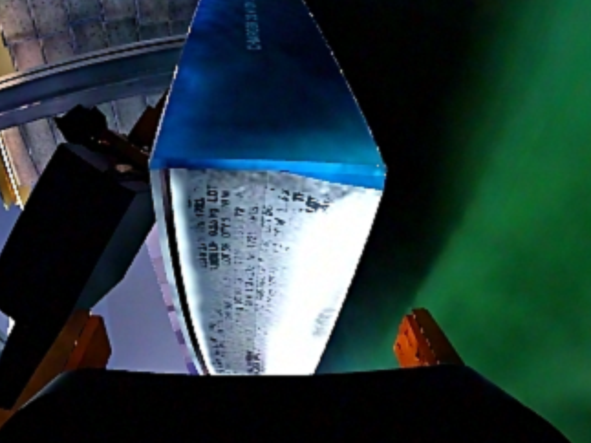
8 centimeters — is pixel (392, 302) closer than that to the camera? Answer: No.
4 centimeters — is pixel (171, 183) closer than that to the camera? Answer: No.
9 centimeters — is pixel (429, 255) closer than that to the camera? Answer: No.
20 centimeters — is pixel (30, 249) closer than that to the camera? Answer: Yes.
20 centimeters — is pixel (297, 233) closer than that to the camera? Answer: Yes.
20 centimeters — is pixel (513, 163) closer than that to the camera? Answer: Yes.
